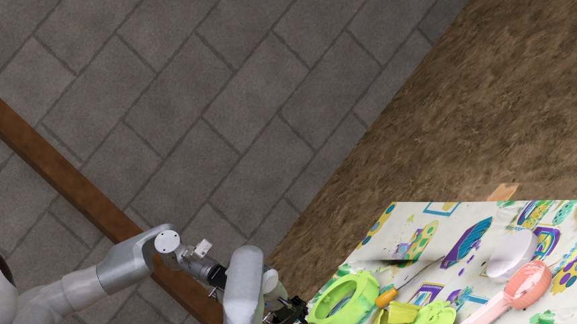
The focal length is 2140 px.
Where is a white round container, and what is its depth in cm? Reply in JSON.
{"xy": [505, 255], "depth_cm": 429.4}
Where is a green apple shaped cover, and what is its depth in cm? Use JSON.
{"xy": [429, 322], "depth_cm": 433.2}
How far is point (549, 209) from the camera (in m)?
4.35
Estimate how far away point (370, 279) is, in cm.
468.8
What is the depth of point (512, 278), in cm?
419.6
